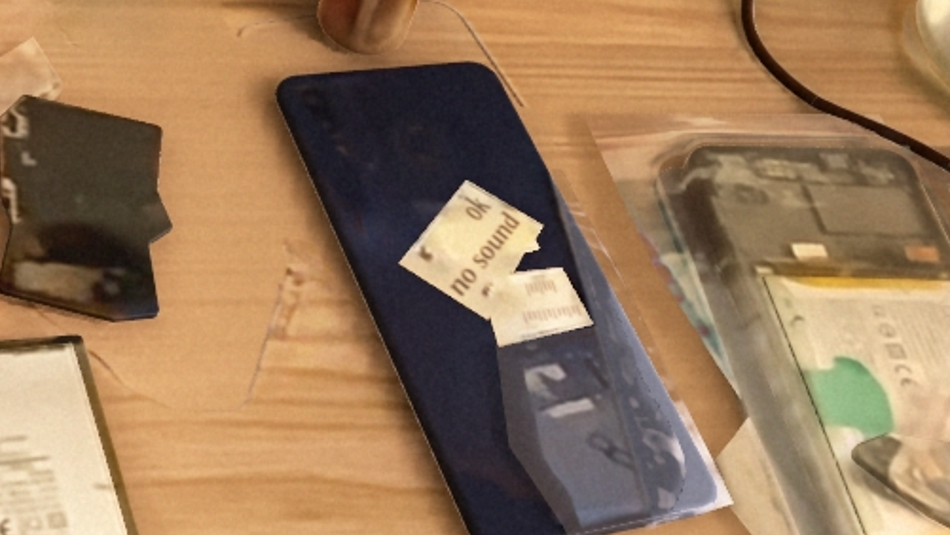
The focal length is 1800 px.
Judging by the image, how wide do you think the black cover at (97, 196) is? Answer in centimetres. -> 4.1
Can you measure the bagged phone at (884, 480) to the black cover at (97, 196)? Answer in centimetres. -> 20.5
